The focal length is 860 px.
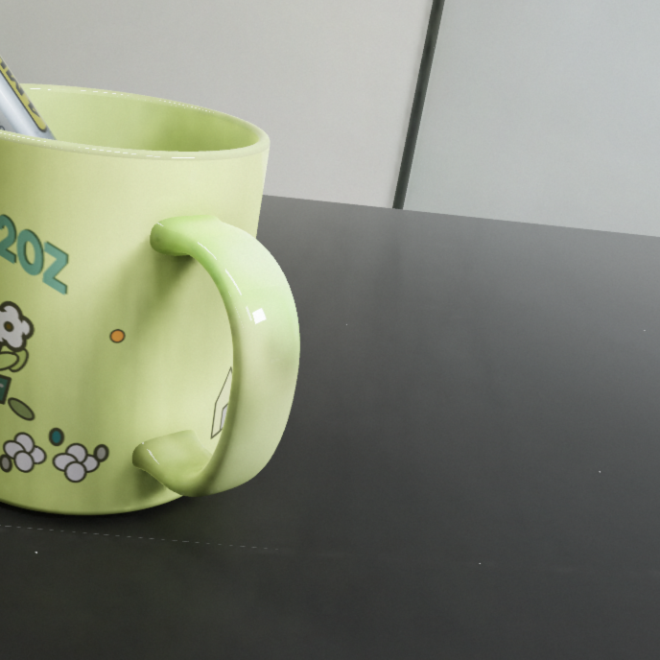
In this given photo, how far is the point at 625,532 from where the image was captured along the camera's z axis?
10.11 inches

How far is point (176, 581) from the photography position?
20.3cm

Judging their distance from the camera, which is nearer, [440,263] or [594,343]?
[594,343]

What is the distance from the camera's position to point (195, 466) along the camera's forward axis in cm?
21.0

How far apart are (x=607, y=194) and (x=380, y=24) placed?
1.159 ft

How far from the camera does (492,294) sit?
0.453m

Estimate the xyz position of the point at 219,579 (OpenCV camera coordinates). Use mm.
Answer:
(-27, 61, 206)

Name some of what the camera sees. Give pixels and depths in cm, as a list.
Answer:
- yellow green mug (165,365): 21.0 cm

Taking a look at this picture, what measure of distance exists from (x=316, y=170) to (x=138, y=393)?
3.297ft

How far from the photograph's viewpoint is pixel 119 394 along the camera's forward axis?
0.207 m

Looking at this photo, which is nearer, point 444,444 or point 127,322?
point 127,322

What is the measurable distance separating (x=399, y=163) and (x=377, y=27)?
0.170m

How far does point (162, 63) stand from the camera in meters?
1.277

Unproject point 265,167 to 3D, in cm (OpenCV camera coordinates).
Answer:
(-1.7, -4.2, 22.1)

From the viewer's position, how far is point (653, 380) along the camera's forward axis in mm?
375

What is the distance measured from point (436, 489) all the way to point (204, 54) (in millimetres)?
1090

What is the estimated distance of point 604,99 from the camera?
973 millimetres

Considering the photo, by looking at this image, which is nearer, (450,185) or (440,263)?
(440,263)
